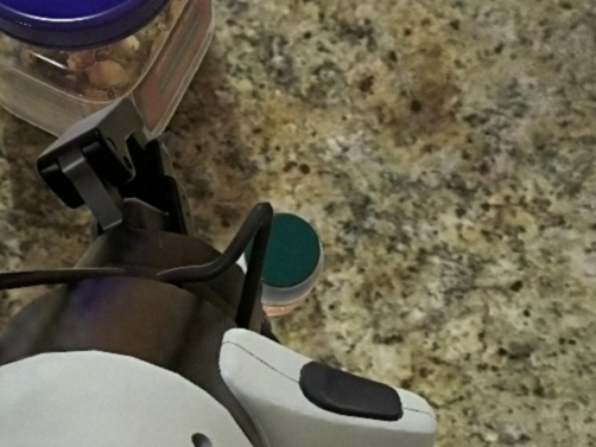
1. For this image, is the point at (211, 68) less than 0.28 meters away from the camera? (yes/no)
no
2. how far away is the point at (340, 101) from the camera in this shot
(Unit: m) Digits only.
0.608
3. Check which of the point at (570, 87) and the point at (17, 372) is farther from the camera.
point at (570, 87)
4. how far is it the point at (266, 364) to the point at (400, 120)
(Unit: m) Digits only.
0.387
